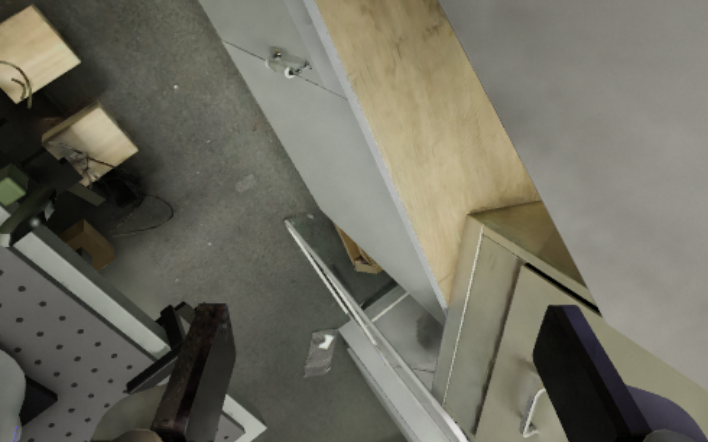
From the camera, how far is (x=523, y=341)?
2.154 ft

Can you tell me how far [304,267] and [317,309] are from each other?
0.221m

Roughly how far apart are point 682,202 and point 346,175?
80.9 cm

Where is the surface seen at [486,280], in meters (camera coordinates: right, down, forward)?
(0.201, 0.091, 0.719)

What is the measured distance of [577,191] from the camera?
0.196m

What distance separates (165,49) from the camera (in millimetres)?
1229

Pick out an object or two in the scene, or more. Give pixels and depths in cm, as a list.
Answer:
- clear bag (321,348): 198.2 cm

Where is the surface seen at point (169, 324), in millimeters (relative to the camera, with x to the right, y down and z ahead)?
(-234, 131, 594)

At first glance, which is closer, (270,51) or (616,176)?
(616,176)

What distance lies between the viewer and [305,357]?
6.450 ft

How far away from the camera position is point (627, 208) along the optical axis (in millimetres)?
175

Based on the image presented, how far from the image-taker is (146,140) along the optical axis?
130.2cm

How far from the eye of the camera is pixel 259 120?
56.44 inches

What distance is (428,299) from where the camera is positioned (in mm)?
1010

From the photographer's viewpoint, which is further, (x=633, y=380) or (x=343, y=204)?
(x=343, y=204)

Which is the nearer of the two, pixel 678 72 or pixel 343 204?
pixel 678 72

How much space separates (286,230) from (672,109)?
1.568 m

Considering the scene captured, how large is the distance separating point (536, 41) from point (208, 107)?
132.5 centimetres
